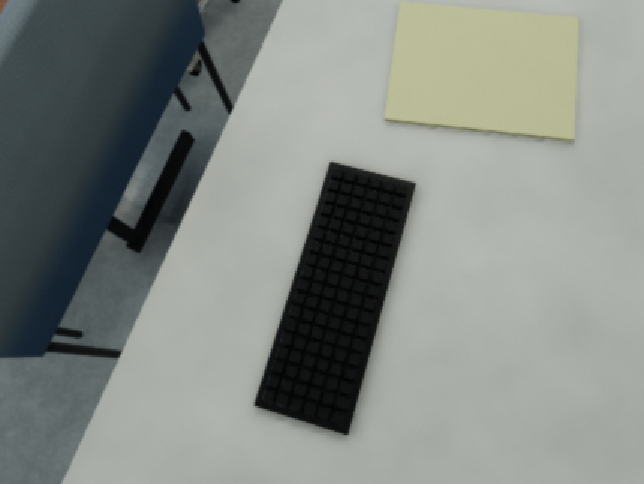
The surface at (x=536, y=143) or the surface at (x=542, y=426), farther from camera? The surface at (x=536, y=143).
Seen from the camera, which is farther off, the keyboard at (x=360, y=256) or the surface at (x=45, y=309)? The surface at (x=45, y=309).
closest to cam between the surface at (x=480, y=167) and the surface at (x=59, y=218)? The surface at (x=480, y=167).
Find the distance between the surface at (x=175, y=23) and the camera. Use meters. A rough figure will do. 1.04m.
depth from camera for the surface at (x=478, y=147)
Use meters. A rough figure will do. 0.77m.
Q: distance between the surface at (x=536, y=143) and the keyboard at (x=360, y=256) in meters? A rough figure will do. 0.32m.
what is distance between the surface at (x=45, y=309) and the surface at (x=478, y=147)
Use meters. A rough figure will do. 0.81m.
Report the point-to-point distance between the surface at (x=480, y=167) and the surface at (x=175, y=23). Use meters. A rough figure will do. 0.68m.
